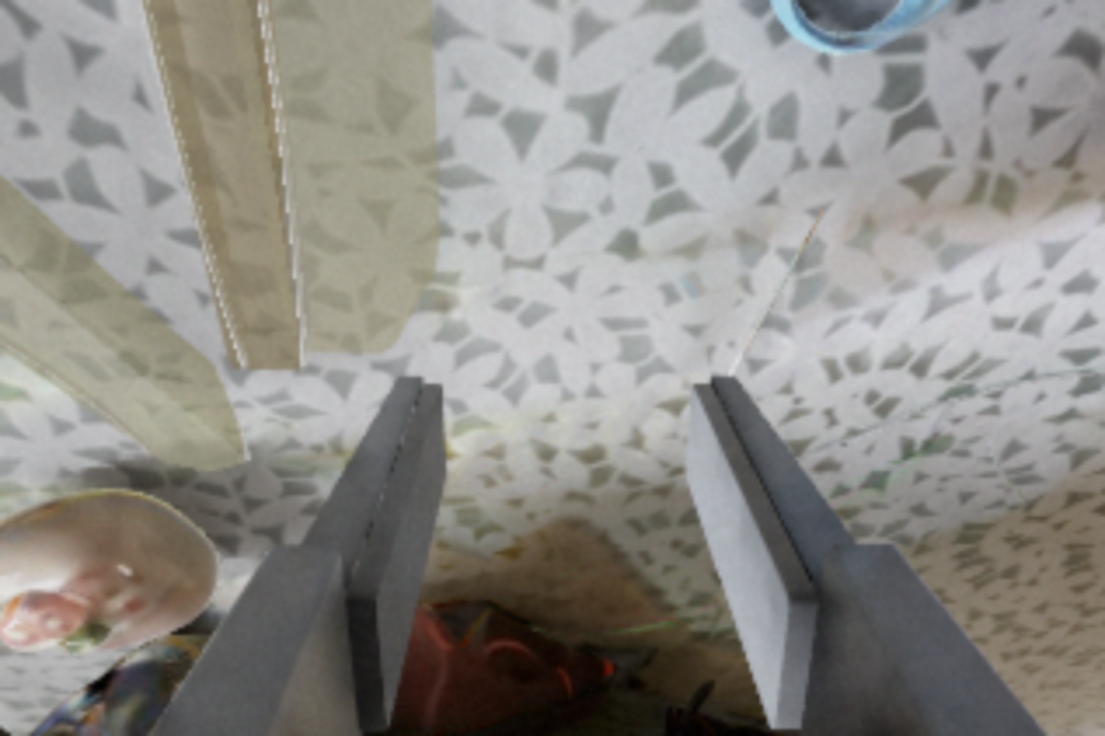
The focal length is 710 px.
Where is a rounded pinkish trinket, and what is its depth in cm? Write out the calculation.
Location: (113, 559)
Edge pixels: (61, 495), (61, 647)
Apparent size = 647 − 495 = 152 px
Actual size ≈ 3.8 cm
Distance = focal length × actual size ÷ apparent size = 710 × 3.8 ÷ 152 = 17.8 cm
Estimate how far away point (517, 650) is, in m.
0.236
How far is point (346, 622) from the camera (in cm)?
7.0
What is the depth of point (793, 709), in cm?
7.4
